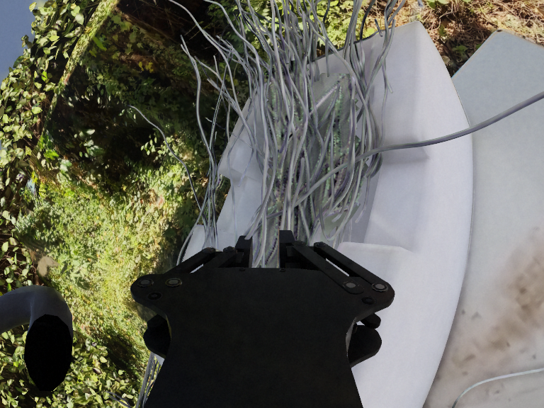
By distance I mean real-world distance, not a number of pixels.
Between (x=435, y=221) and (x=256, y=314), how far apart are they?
17.6 centimetres

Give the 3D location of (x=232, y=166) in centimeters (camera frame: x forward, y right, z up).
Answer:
(35.6, -5.2, 4.9)

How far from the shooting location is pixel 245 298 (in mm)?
79

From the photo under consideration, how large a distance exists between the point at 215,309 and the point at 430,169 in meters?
0.184

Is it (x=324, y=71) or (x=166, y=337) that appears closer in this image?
(x=166, y=337)

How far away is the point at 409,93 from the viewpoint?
7.32 inches

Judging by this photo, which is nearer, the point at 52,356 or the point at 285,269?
the point at 52,356

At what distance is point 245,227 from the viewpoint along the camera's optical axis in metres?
0.362

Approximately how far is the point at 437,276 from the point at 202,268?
0.631 ft

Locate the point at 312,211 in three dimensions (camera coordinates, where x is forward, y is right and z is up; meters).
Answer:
(0.235, 0.036, -0.006)

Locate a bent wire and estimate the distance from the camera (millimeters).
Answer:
(260, 76), 247 millimeters

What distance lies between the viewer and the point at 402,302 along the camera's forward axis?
154 mm

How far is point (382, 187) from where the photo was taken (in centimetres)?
20.7

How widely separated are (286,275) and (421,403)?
0.283 m

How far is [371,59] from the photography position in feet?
0.773

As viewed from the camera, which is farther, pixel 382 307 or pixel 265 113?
pixel 265 113

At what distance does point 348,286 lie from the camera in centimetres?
8.5

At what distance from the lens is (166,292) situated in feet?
0.261
